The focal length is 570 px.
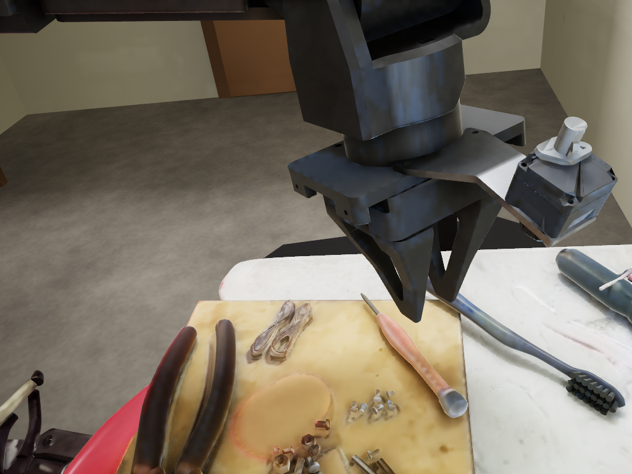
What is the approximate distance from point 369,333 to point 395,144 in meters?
0.170

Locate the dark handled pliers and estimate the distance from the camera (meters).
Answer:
(147,457), 0.301 meters

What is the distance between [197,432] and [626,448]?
0.753 feet

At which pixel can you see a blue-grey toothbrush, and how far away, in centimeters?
(586, 390), 32.1 centimeters

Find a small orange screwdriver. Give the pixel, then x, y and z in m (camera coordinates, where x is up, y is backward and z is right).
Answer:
(396,336), at (-0.063, -0.360, 0.051)

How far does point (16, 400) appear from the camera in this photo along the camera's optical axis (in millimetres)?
564

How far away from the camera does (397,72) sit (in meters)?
0.227

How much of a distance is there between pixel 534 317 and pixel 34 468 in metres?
0.450

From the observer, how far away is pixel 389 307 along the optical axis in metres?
0.402

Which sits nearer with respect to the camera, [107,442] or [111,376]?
[107,442]

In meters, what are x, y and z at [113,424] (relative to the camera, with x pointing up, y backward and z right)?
(-0.159, -0.483, -0.172)

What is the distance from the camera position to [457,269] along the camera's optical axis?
30.7cm

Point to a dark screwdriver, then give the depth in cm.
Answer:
[570, 258], 40.0 cm

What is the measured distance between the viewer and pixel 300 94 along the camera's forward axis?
0.875ft

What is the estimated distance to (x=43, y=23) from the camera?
0.287 meters

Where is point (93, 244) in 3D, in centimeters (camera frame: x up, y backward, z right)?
(-2.3, -187.6, -73.3)

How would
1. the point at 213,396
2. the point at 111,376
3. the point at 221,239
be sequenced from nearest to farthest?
1. the point at 213,396
2. the point at 111,376
3. the point at 221,239

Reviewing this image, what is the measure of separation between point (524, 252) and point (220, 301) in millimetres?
239

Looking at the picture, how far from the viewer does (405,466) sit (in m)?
0.299

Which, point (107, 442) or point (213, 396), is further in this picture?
point (107, 442)

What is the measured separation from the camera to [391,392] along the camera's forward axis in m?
0.334
